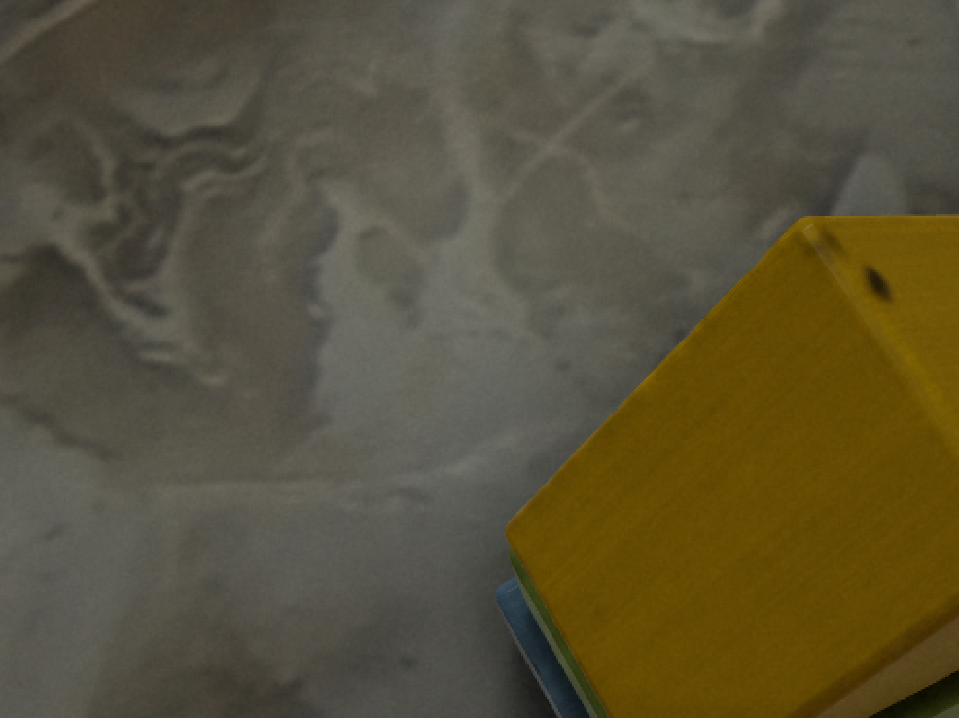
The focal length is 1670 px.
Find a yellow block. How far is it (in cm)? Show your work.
Position in the image: (681, 557)
Edges: (723, 296), (927, 686)
Span in the image = √((927 - 723)² + (686 - 296)²) = 440 px
Actual span ≈ 3.3 cm
Distance from the camera = focal length × actual span / span in the image = 1670 × 3.3 / 440 = 12.5 cm
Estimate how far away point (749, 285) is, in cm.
11.9
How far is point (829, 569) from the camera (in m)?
0.12
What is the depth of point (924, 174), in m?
0.18
